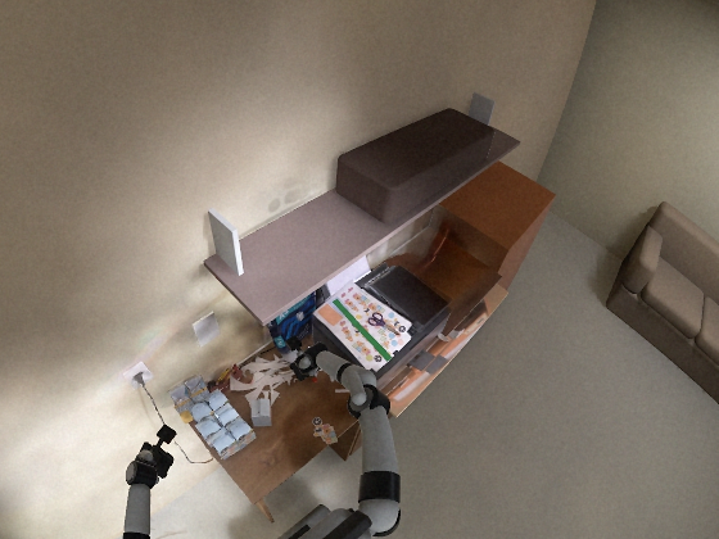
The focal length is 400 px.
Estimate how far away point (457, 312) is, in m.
1.665
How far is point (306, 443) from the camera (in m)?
1.281
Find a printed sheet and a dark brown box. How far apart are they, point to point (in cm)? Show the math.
Printed sheet: at (331, 317), depth ≈ 144.4 cm
Dark brown box: at (402, 176), depth ≈ 109.6 cm
Offset across the image ≈ 47.3 cm
Depth offset = 144.4 - 109.6 = 34.8 cm
Total distance = √(offset across the image² + depth offset²) = √(47.3² + 34.8²) = 58.7 cm
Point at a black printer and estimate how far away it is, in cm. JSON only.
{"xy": [396, 293], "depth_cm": 152.7}
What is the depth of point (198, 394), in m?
1.264
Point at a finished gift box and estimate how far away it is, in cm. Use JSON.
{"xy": [245, 438], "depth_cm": 122.6}
